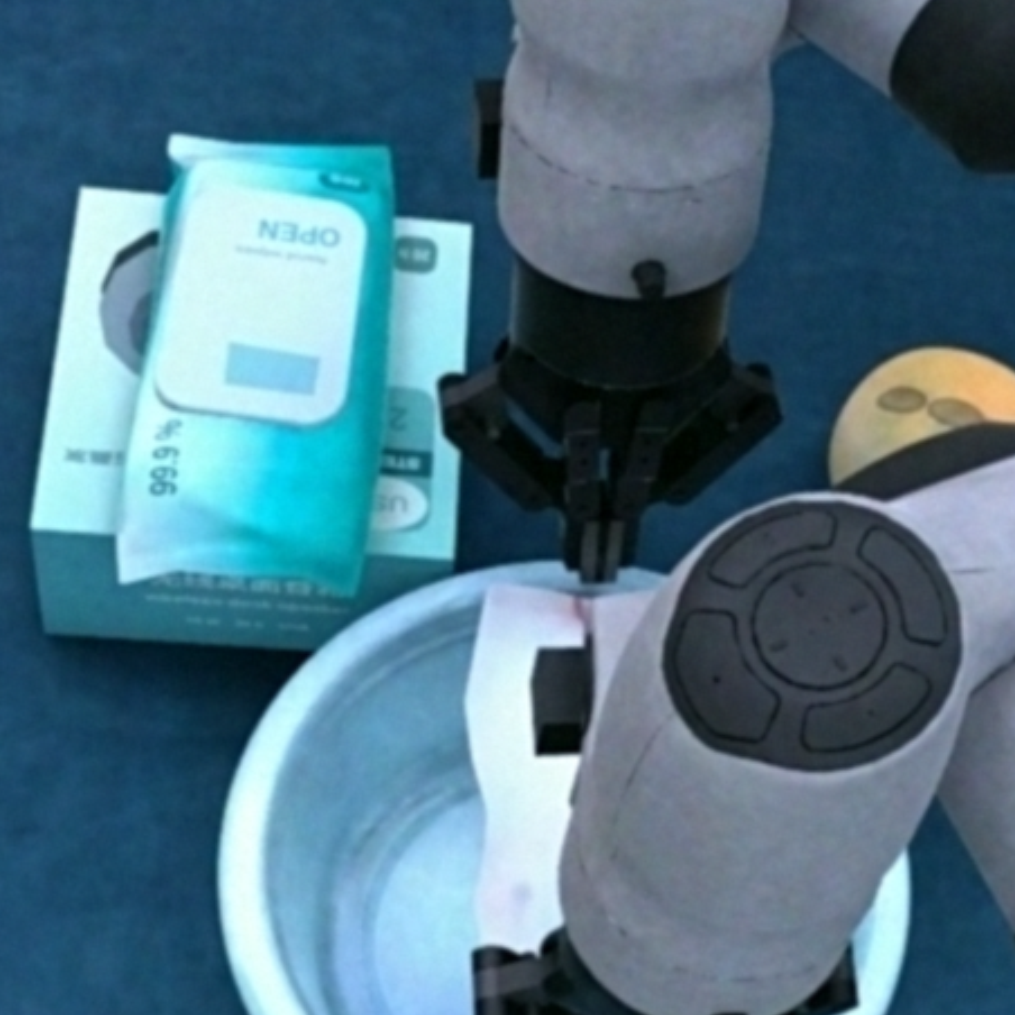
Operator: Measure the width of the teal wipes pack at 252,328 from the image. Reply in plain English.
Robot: It's about 9.5cm across.
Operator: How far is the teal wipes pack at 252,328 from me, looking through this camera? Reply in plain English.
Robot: It's 104.3cm away.
